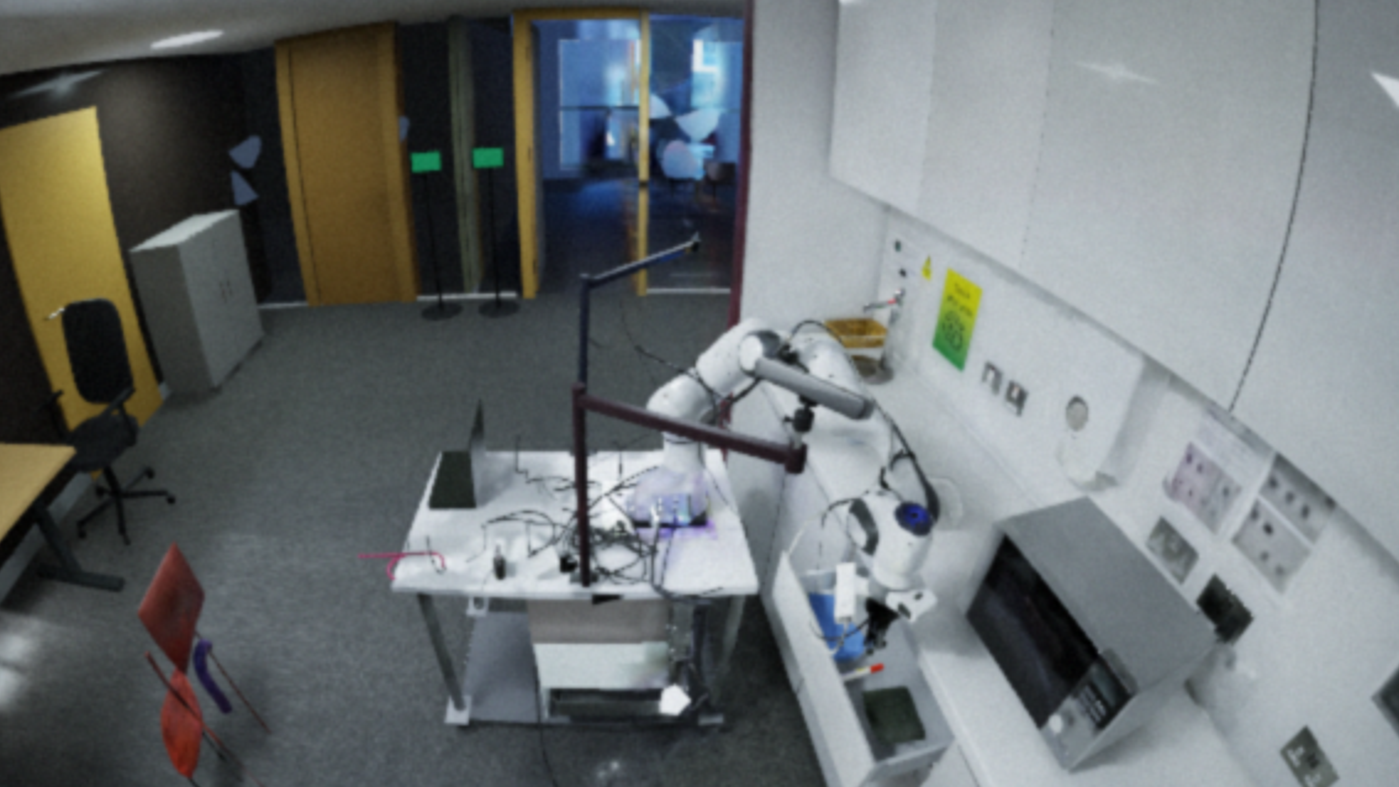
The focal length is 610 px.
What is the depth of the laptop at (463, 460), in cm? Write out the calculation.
Physical size ≈ 33.3 cm
Edge pixels: (450, 510), (480, 400)
Apparent size = sqrt((480 - 450)^2 + (510 - 400)^2) = 114 px
Depth = focal length * physical size / apparent size = 610 * 33.3 / 114 = 178.2 cm
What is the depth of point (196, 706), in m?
1.250
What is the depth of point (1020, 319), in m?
1.476
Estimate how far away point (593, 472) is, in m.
1.821
